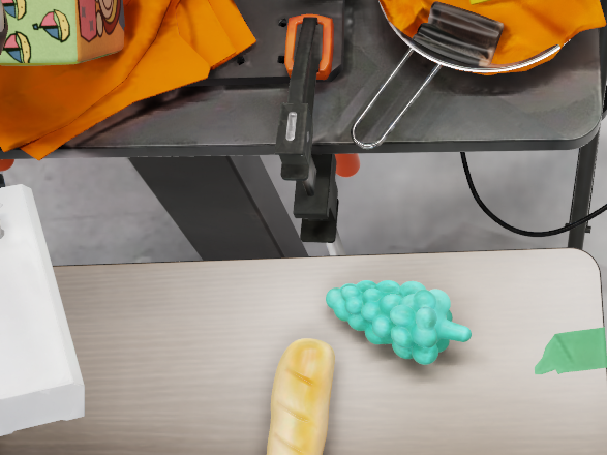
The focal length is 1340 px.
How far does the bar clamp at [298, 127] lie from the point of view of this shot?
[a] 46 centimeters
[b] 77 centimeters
b
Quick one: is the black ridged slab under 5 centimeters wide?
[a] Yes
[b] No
a
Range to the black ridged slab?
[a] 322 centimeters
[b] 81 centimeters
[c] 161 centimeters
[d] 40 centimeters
b
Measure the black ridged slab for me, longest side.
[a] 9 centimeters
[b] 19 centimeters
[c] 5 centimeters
c
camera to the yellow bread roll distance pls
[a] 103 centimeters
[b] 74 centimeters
b
